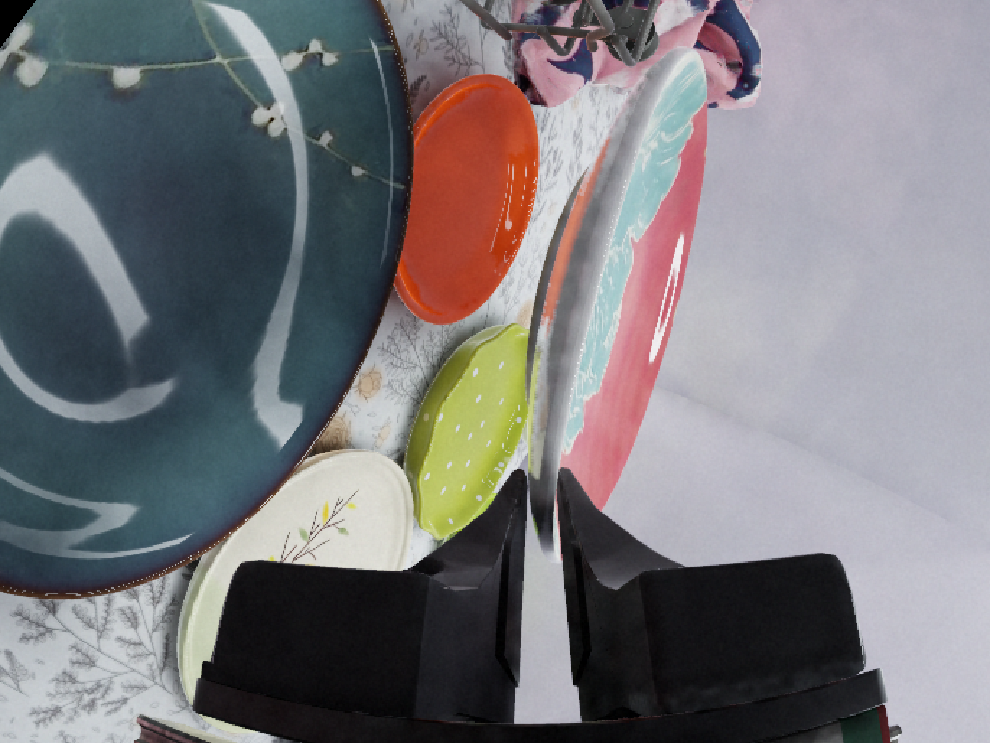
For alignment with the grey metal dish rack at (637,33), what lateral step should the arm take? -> The lateral shift required before the jaws line up with the grey metal dish rack is 49 mm right.
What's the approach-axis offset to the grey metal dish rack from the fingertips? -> Along where the gripper points, the separation between its tips and the grey metal dish rack is 169 mm.
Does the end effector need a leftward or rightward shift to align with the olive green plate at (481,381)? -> Relative to my fingers, the olive green plate at (481,381) is on my left.
